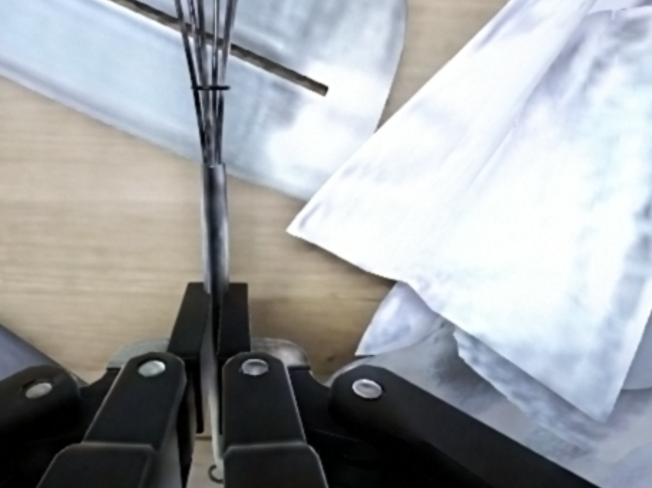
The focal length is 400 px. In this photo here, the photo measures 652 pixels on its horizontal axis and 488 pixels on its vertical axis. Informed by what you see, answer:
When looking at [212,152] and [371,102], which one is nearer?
[212,152]

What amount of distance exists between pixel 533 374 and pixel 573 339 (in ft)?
0.04

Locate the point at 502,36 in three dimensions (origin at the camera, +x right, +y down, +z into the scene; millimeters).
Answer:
(34, -42, 95)

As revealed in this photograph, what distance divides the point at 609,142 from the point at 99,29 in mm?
127

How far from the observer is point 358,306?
15.3 centimetres

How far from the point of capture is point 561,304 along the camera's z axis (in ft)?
0.36

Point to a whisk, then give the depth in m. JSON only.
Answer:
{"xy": [211, 198], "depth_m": 0.091}

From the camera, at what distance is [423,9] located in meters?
0.12

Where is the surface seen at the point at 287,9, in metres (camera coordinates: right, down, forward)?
(-0.012, -0.063, 0.113)

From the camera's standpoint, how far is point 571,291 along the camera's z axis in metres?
0.11

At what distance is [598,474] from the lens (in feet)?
0.59

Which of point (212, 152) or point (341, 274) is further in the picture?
point (341, 274)

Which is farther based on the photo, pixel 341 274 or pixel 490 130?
pixel 341 274

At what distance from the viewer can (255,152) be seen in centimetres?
12.4

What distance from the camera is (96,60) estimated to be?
106mm

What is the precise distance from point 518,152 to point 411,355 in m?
0.07

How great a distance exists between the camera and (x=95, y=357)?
0.14m
